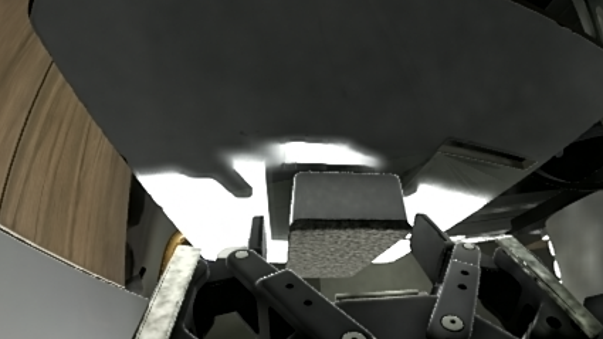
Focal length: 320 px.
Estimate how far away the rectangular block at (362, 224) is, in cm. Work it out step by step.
Actual size ≈ 5.2 cm
Opposite edges: (289, 224), (411, 224)
Apparent size = 411 - 289 = 122 px
Distance from the camera = focal length · actual size / apparent size = 320 · 5.2 / 122 = 13.6 cm
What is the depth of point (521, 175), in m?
0.135
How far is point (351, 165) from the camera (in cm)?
13.4
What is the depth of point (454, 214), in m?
0.193
